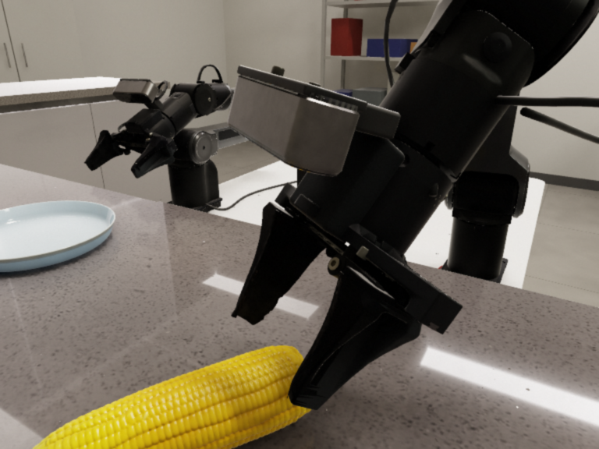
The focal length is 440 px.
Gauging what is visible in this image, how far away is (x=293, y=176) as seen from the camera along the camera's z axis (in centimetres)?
112.5

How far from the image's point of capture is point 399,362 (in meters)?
0.312

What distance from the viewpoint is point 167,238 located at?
1.667 ft

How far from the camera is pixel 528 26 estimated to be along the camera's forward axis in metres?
0.207

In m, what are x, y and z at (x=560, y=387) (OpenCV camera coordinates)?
(0.174, 0.109, 0.291)

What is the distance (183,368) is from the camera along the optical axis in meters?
0.305

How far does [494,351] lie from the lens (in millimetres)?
325

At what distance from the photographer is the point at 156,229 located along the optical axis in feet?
1.743

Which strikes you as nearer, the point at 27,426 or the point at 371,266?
the point at 371,266

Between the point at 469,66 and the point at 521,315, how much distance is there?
247 millimetres

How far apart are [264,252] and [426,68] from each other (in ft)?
0.444

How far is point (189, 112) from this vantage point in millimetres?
795

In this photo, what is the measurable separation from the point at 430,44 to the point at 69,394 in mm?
300

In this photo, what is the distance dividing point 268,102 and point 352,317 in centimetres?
9.6

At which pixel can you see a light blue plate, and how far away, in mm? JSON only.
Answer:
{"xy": [34, 224], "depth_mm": 537}

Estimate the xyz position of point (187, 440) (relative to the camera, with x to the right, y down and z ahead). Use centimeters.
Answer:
(-5.5, 10.7, 21.6)

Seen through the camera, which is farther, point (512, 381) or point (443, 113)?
point (512, 381)

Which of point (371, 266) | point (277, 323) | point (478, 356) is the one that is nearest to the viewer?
point (371, 266)
